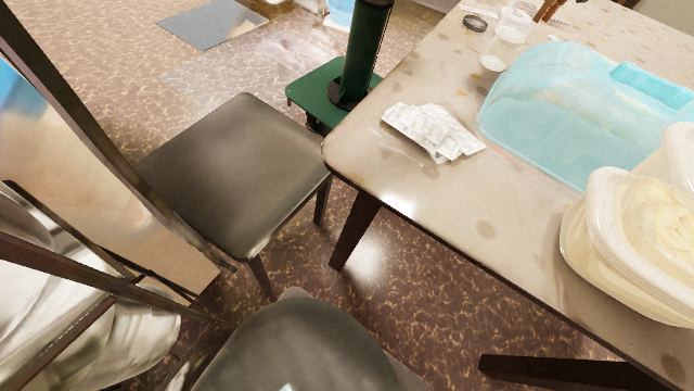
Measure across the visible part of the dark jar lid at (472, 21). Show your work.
Actual span ≈ 7.4 cm
Edge pixels: (463, 17), (486, 29)
Apparent span = √((486 - 463)² + (29 - 17)²) = 26 px
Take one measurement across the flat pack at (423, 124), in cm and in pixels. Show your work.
Actual span ≈ 9.8 cm
Edge pixels: (396, 109), (444, 136)
Apparent span = √((444 - 396)² + (136 - 109)²) = 55 px
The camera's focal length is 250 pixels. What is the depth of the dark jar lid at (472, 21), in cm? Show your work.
Distance from the camera = focal length × actual span / apparent span = 250 × 7.4 / 26 = 71.2 cm
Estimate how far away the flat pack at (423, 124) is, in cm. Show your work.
Distance from the camera = focal length × actual span / apparent span = 250 × 9.8 / 55 = 44.5 cm
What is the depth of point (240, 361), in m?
0.480
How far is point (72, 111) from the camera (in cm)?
18.0
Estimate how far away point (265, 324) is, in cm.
51.6
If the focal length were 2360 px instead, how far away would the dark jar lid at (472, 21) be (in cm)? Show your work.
Distance from the camera = focal length × actual span / apparent span = 2360 × 7.4 / 26 = 671.7 cm
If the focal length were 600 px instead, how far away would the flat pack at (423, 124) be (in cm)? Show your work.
Distance from the camera = focal length × actual span / apparent span = 600 × 9.8 / 55 = 106.9 cm
